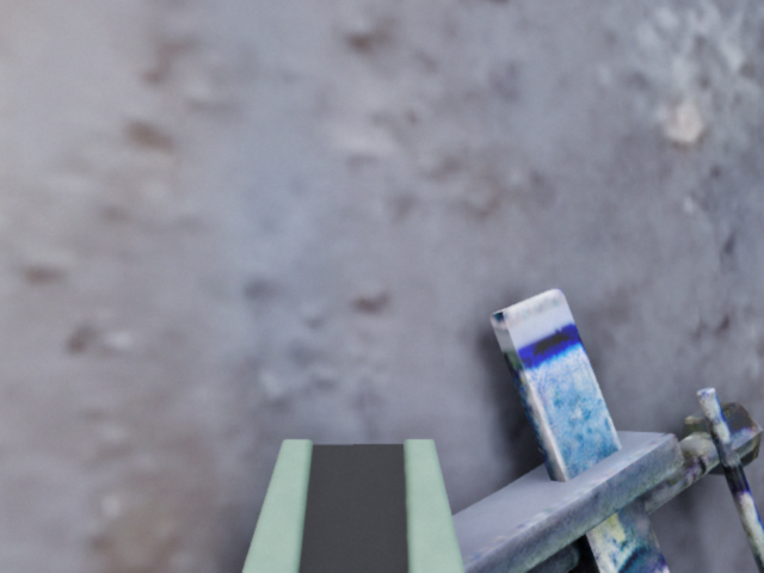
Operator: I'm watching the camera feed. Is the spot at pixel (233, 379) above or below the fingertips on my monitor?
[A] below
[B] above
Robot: [B] above
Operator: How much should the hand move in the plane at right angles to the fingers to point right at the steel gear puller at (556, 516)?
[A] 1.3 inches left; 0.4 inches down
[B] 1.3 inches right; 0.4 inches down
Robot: [B] 1.3 inches right; 0.4 inches down
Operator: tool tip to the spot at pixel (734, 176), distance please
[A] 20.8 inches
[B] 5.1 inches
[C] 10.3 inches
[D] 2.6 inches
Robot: [B] 5.1 inches
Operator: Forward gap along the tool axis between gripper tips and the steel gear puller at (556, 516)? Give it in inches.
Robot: 0.4 inches
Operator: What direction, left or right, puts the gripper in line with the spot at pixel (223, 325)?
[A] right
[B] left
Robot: [B] left
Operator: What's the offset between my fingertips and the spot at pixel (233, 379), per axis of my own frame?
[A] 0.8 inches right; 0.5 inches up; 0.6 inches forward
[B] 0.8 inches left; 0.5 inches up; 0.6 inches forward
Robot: [B] 0.8 inches left; 0.5 inches up; 0.6 inches forward
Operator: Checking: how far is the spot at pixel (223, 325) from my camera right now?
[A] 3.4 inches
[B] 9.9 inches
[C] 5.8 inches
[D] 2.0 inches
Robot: [C] 5.8 inches
